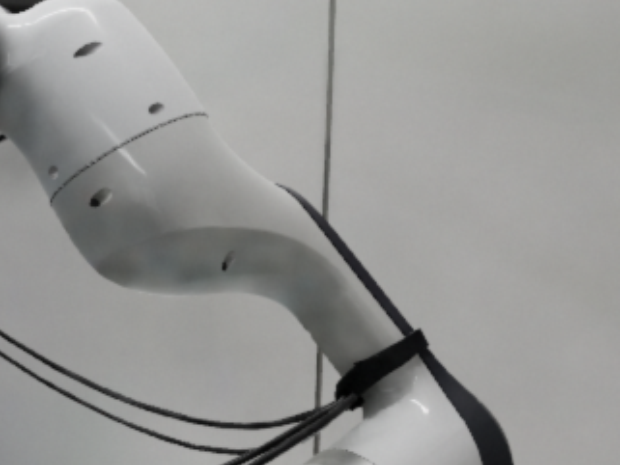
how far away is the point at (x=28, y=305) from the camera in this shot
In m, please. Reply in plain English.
Around 1.37 meters.

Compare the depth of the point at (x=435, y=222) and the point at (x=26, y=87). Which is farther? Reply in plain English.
That would be the point at (x=435, y=222).

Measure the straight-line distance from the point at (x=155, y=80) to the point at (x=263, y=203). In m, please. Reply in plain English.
Straight line: 0.10 meters.

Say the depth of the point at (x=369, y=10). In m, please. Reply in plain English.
1.30 meters from the camera.

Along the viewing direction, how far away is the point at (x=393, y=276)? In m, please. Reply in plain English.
Close to 1.36 meters.

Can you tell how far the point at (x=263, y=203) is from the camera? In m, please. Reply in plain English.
0.67 meters, roughly.

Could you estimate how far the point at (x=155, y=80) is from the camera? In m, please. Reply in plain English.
Somewhere near 0.65 meters.

